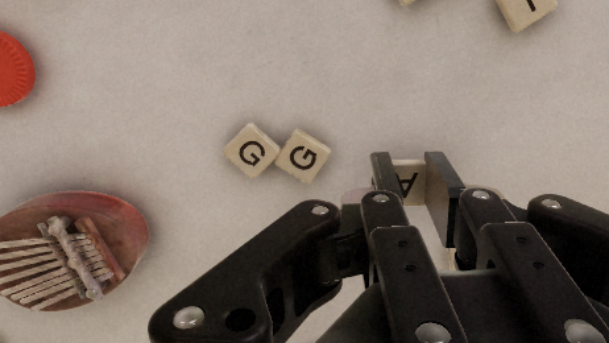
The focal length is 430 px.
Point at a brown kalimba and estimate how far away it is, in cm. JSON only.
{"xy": [24, 252], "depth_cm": 18.5}
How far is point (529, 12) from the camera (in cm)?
17.5
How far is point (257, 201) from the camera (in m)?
0.207
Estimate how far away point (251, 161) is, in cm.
19.4
